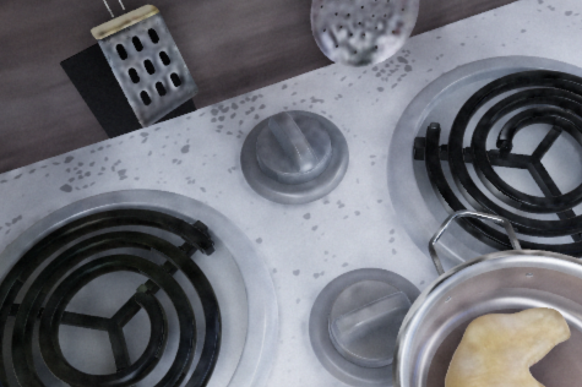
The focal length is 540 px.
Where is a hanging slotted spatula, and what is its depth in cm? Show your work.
Location: (130, 28)
Edge pixels: (116, 79), (177, 47)
Span in pixels = √((177 − 116)² + (79 − 47)²) = 69 px
Physical span ≈ 2.8 cm
Depth = focal length × physical span ÷ span in pixels = 540 × 2.8 ÷ 69 = 21.9 cm
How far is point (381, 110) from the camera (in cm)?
28.0
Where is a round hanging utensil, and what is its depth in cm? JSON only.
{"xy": [385, 36], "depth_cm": 25.9}
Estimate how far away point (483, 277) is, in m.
0.21
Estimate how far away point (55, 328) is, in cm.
22.1
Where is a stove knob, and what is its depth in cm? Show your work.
Location: (293, 157)
Edge pixels: (256, 142), (330, 155)
Span in pixels = √((330 − 256)² + (155 − 142)²) = 75 px
Physical span ≈ 3.7 cm
Depth = focal length × physical span ÷ span in pixels = 540 × 3.7 ÷ 75 = 26.6 cm
